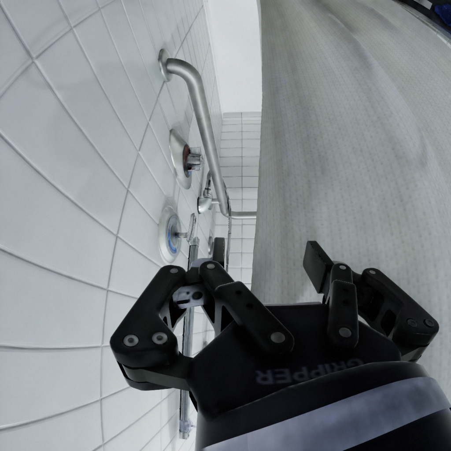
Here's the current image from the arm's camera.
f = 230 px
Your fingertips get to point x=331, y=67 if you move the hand 136 mm right, 204 mm up and 197 mm forward.
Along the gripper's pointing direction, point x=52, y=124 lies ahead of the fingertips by 34 mm.
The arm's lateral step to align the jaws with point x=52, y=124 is 192 mm left.
